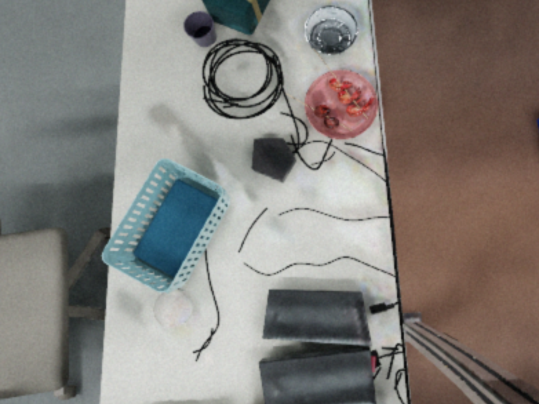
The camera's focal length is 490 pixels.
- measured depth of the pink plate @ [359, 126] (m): 1.30
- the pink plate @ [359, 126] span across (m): 0.19
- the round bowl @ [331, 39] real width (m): 0.15
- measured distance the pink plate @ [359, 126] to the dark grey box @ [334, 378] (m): 0.61
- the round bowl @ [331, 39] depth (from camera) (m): 1.37
